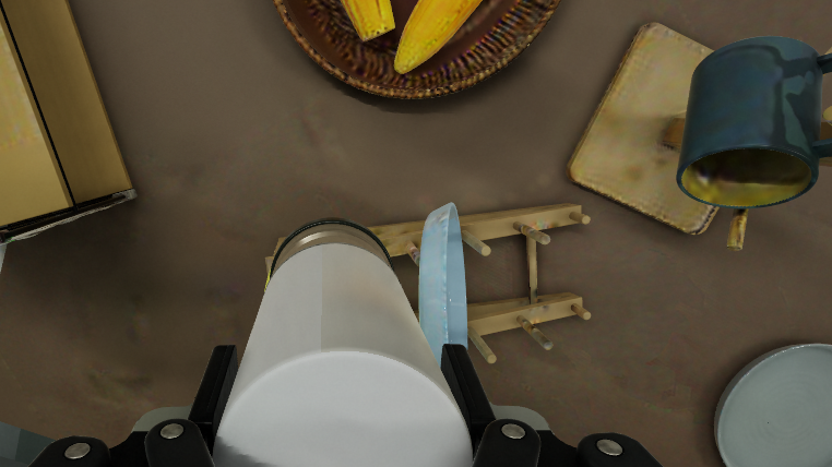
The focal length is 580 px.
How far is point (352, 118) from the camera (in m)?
0.576
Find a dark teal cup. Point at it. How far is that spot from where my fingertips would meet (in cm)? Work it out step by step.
Where the fingertips would meet: pixel (339, 365), depth ≈ 17.7 cm
Dark teal cup: pixel (729, 133), depth ≈ 38.0 cm
Ahead = object depth − fingertip depth = 38.0 − 17.7 = 20.3 cm
Right of the fingertips ≈ 25.9 cm
Down from the fingertips ≈ -12.0 cm
Total distance = √(ahead² + right² + down²) = √(20.3² + 25.9² + (-12.0)²) = 35.0 cm
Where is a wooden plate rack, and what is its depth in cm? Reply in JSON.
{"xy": [513, 316], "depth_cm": 58.7}
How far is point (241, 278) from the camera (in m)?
0.614
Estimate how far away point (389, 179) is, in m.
0.591
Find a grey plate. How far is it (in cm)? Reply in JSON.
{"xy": [822, 392], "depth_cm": 65.5}
